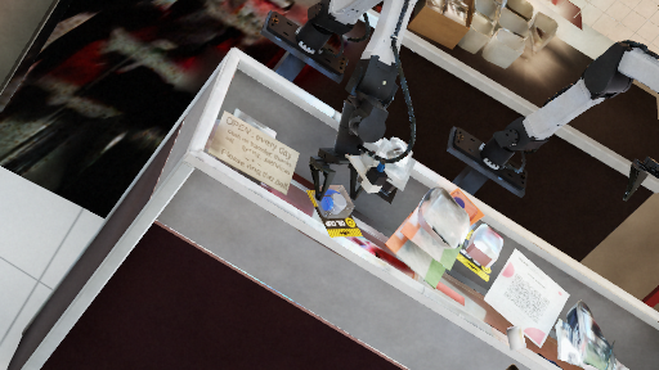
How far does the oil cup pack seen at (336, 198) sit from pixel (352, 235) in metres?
0.08 m.
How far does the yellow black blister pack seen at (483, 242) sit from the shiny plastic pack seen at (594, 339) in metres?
0.31 m.
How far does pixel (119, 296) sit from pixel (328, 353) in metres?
0.46 m.
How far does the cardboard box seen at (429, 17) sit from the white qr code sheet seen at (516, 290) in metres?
0.87 m.
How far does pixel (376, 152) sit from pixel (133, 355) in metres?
0.70 m.
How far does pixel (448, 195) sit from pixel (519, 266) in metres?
0.27 m.
